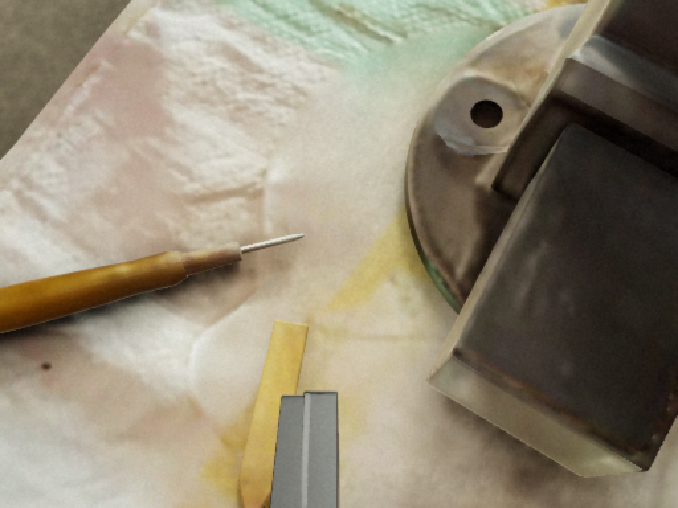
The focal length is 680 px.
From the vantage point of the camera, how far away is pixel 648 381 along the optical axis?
0.598 feet

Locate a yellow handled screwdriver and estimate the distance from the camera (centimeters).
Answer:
(20,304), 25.1 centimeters

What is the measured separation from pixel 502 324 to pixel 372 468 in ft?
0.306

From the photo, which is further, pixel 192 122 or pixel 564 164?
pixel 192 122

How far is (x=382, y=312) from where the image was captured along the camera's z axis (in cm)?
26.6

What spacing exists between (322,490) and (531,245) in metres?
0.105

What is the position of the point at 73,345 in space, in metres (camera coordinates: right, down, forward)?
(-0.102, 0.036, 0.263)

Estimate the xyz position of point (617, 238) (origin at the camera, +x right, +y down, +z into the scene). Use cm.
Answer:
(7.8, -0.4, 19.1)

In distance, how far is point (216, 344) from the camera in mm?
263

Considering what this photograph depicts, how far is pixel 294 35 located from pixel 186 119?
0.061m

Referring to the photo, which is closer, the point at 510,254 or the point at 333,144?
the point at 510,254

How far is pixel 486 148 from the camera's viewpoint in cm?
27.5

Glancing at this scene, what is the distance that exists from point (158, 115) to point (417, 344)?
0.145m

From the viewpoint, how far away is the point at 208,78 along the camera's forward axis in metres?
0.294

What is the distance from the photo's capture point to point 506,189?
0.254 meters

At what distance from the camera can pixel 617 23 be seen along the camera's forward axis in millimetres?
192

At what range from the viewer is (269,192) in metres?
0.280

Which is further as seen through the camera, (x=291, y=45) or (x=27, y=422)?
(x=291, y=45)
